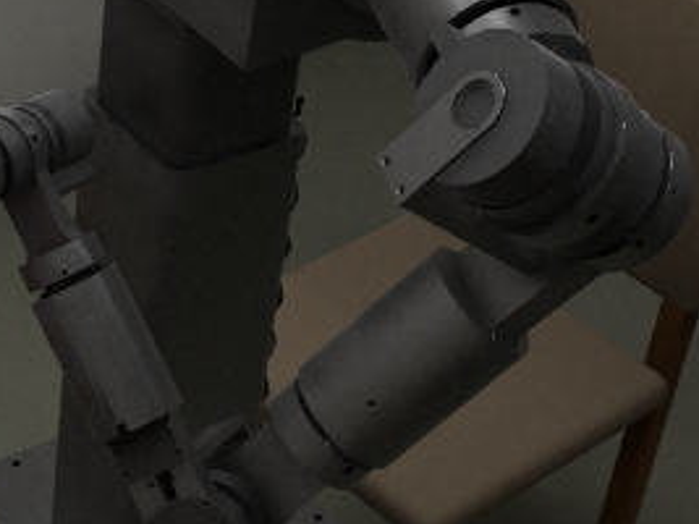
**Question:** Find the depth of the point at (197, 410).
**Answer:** 2.23 m

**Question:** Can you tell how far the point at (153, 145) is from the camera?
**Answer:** 2.04 m

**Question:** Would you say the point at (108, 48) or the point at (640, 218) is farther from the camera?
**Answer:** the point at (108, 48)

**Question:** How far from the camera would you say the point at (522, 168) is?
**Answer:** 1.50 m

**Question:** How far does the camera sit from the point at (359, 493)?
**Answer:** 2.64 m

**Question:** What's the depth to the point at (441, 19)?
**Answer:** 1.61 m

